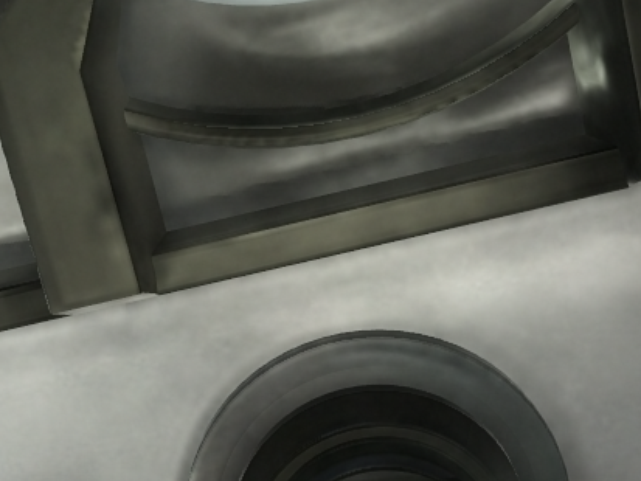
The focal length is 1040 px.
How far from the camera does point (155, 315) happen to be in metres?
0.130

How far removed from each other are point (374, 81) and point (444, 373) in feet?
0.121

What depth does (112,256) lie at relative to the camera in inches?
4.25

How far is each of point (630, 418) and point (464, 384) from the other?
0.022 metres

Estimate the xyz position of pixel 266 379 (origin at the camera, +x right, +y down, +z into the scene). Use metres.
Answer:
(-0.007, 0.017, 0.129)

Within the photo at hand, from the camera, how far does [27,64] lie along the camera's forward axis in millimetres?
103

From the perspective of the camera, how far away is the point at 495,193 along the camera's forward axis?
0.116m

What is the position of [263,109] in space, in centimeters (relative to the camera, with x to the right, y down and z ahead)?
(-0.7, -1.6, 12.4)

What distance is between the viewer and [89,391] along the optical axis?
0.132 m

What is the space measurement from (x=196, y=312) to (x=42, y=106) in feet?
0.119

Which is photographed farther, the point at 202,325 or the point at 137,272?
the point at 202,325

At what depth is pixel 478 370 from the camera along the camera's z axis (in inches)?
5.09

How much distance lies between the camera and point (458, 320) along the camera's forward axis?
131mm

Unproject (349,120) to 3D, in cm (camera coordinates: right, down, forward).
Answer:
(0.3, -1.4, 11.9)

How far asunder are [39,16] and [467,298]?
62mm

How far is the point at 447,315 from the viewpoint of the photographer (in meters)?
0.131

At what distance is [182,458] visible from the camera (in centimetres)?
13.4

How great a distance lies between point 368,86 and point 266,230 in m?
0.022
